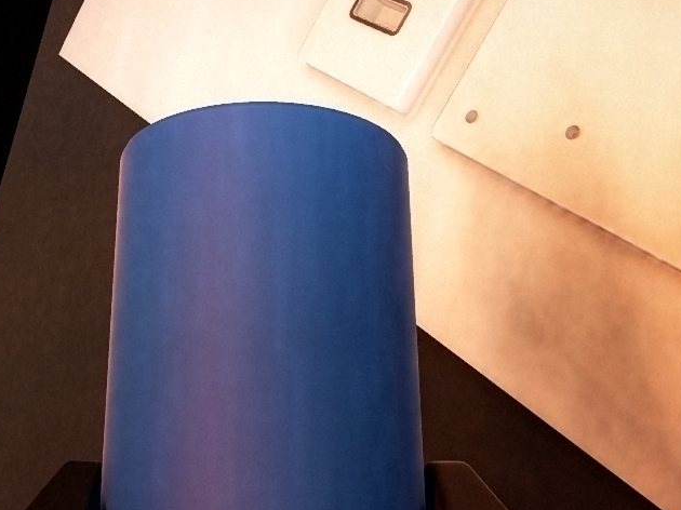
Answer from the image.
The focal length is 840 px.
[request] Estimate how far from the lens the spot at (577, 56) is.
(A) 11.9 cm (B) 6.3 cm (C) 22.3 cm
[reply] (C) 22.3 cm
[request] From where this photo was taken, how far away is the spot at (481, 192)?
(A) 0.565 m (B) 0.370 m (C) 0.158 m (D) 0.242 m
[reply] (D) 0.242 m
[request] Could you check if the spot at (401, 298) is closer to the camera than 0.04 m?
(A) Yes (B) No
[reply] (B) No
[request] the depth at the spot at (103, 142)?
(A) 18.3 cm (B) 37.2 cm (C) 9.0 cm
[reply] (B) 37.2 cm
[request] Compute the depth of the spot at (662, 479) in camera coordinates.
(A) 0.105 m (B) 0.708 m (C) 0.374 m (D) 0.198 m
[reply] (D) 0.198 m
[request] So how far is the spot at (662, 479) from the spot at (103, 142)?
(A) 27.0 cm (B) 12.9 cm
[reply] (A) 27.0 cm
